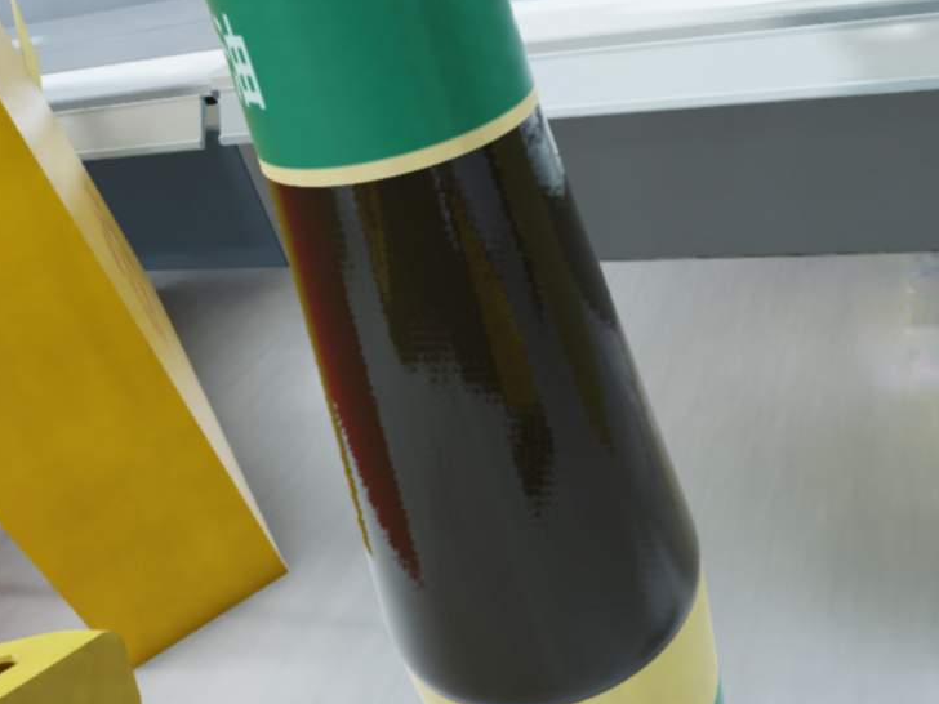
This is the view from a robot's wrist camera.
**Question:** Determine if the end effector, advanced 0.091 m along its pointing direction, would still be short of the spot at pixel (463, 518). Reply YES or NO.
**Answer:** NO

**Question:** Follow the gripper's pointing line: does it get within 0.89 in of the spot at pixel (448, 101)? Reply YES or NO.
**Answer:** NO

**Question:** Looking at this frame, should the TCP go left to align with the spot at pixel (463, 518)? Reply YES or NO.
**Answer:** YES

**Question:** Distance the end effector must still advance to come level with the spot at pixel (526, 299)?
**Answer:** Roughly 42 mm

